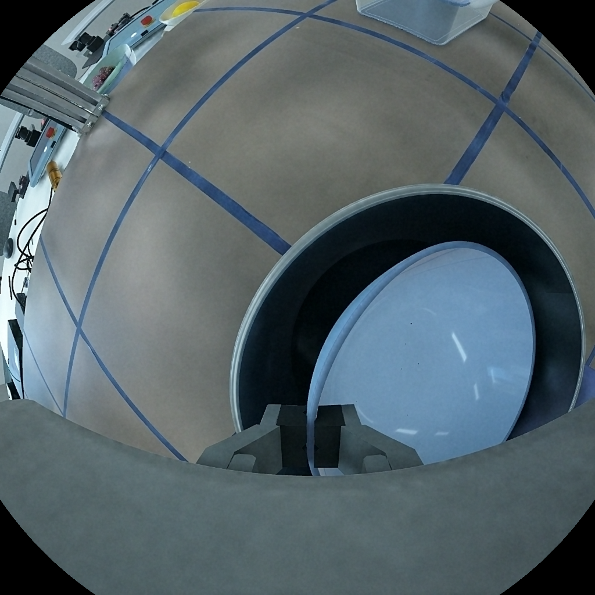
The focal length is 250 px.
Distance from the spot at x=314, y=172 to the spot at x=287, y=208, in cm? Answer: It's about 3.4 cm.
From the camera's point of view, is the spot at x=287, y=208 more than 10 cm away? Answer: Yep.
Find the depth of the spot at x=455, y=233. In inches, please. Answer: It's roughly 4.4 in from the lens.
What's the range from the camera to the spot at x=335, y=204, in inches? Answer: Roughly 6.5 in.
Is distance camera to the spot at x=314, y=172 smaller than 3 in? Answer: Nope.
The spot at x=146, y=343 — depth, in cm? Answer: Approximately 20.8 cm.
